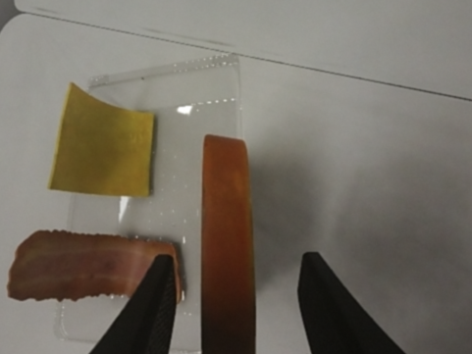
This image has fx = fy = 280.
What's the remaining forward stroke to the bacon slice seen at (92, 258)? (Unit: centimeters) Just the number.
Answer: 8.6
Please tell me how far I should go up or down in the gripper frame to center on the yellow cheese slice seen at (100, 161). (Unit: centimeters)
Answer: 2.2 down
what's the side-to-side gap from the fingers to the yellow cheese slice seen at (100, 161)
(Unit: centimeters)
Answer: 10.8 left
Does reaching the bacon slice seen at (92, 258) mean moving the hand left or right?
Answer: left
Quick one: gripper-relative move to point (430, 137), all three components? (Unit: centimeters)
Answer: 14.6 right, 0.7 up, 11.4 forward
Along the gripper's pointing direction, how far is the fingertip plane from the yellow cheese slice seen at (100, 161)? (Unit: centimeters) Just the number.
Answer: 13.3
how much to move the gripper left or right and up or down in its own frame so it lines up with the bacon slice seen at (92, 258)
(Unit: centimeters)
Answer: 10.7 left, 8.3 down
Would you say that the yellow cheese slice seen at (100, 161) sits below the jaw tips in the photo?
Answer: no
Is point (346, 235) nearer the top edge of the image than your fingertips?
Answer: yes
